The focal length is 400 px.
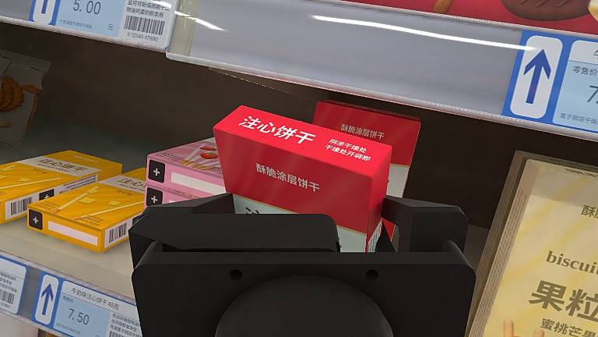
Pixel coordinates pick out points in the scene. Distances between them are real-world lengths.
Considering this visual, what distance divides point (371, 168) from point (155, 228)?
3.28 inches

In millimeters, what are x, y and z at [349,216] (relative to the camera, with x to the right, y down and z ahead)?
(22, 21, 175)

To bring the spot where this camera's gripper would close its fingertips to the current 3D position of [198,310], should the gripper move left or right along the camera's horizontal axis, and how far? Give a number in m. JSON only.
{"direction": "left", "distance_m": 0.032}

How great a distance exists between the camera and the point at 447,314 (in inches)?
4.89

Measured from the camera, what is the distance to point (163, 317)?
4.91 inches

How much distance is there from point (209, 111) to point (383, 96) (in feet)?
1.693

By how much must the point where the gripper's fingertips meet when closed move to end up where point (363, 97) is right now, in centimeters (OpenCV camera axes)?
(9.1, -12.1, 35.8)

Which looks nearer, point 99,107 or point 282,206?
point 282,206

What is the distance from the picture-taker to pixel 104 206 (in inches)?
14.83

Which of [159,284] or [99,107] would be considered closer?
[159,284]

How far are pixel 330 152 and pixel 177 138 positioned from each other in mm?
563

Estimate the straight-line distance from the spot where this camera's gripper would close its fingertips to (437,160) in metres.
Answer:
0.398

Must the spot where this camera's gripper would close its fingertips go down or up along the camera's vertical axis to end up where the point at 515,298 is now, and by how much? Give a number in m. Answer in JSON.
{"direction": "down", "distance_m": 0.050}

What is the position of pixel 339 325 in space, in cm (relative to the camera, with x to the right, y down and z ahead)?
(1.0, 4.0, 10.2)

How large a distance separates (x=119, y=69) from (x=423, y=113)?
1.662 feet

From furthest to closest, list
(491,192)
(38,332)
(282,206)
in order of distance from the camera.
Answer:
(491,192) → (38,332) → (282,206)

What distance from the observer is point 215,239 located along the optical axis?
0.133 meters

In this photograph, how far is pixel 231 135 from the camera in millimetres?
185

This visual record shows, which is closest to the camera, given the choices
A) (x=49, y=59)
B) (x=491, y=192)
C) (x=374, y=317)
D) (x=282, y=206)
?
(x=374, y=317)

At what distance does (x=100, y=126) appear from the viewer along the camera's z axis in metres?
0.726

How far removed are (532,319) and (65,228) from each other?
353 mm

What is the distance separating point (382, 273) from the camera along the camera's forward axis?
4.66 inches

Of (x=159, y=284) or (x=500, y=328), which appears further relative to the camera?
(x=500, y=328)

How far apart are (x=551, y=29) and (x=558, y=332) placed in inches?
6.11

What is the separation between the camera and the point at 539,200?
7.93 inches

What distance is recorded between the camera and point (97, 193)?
403 millimetres

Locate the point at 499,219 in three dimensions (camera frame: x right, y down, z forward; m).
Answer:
(0.123, 0.031, 0.247)
